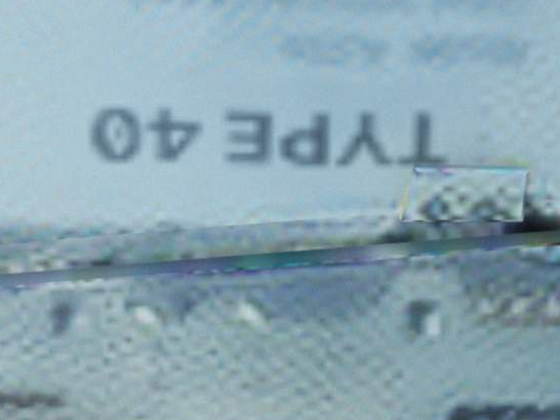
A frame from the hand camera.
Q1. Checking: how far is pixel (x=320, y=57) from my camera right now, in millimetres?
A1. From the lens, pixel (x=320, y=57) is about 112 mm away.

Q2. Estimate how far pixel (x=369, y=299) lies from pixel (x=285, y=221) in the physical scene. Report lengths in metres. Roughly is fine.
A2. From pixel (x=285, y=221) to pixel (x=369, y=299) it is 0.01 m.

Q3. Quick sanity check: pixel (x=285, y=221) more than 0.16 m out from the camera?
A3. No.

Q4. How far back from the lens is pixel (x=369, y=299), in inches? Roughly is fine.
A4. The camera is separated from pixel (x=369, y=299) by 5 in.

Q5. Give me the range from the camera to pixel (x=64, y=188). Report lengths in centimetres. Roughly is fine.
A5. The depth of pixel (x=64, y=188) is 12 cm.

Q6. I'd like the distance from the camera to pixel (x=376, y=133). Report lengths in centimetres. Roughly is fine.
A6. Pixel (x=376, y=133) has a depth from the camera of 11 cm.

